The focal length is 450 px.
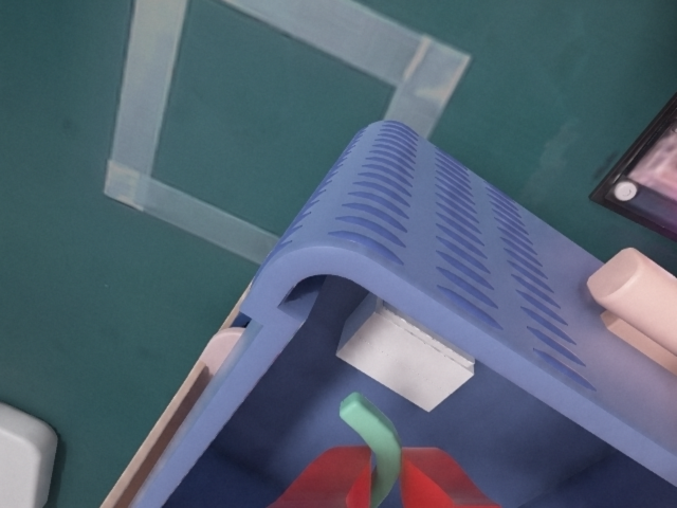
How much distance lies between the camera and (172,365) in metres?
0.27

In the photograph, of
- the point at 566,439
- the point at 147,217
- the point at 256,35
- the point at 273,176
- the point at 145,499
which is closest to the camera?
the point at 145,499

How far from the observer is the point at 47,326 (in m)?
0.27

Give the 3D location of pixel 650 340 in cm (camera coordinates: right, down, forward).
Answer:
(5.2, 1.4, 7.5)

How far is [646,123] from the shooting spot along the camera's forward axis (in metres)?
0.16

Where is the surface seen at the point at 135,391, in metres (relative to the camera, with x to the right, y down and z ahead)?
(-0.128, 0.087, 0.284)

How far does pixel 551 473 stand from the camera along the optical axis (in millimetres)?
151

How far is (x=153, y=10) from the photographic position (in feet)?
0.56

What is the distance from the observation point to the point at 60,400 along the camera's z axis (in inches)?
11.99

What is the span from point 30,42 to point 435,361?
20.4cm

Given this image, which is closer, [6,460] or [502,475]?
[502,475]

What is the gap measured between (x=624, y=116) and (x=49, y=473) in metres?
0.43

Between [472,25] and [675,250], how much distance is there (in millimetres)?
118

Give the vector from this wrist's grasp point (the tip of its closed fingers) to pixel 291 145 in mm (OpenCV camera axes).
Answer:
(-18, -89, 88)

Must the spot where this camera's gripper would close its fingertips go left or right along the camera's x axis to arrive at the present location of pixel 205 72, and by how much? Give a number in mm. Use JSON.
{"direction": "left", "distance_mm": 51}

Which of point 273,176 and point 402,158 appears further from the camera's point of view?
point 273,176

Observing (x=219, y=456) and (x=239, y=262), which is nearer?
(x=219, y=456)

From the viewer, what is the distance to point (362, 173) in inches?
2.77

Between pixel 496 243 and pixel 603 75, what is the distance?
11.5cm

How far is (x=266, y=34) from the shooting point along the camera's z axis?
0.17 m

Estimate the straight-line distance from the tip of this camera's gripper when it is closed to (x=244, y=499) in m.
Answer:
0.10

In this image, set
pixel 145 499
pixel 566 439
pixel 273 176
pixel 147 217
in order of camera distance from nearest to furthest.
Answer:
pixel 145 499
pixel 566 439
pixel 273 176
pixel 147 217

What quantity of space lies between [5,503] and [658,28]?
1.622ft

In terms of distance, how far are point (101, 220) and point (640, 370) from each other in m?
0.23

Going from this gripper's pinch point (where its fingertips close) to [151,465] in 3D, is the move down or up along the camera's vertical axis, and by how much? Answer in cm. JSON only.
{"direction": "down", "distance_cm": 5.0}

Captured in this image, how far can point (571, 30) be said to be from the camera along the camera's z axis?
148 mm

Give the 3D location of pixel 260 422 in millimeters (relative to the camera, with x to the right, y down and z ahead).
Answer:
(-29, 63, 167)
